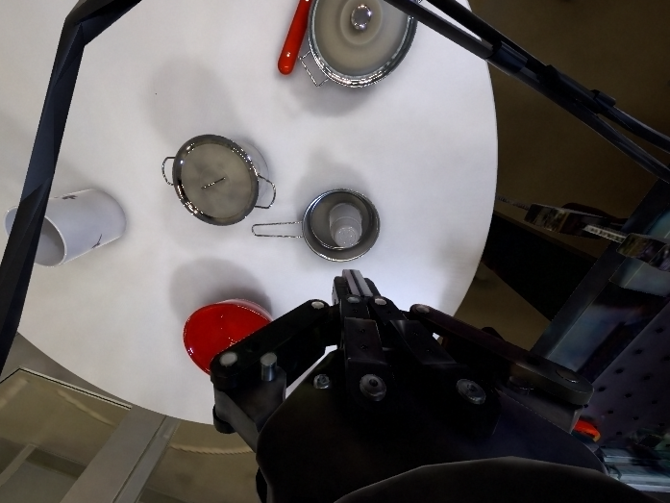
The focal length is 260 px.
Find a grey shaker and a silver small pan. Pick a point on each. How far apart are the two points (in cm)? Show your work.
Grey shaker: pixel (347, 224), depth ≈ 28.0 cm
Silver small pan: pixel (319, 225), depth ≈ 35.6 cm
Difference across the image ≈ 2.5 cm
Depth difference = 35.6 - 28.0 = 7.6 cm
Straight-line distance = √(difference across the image² + depth difference²) = √(2.5² + 7.6²) = 8.0 cm
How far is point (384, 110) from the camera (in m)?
0.293
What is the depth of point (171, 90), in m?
0.316
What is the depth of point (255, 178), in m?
0.275
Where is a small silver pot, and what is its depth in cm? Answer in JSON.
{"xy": [412, 32], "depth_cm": 23.4}
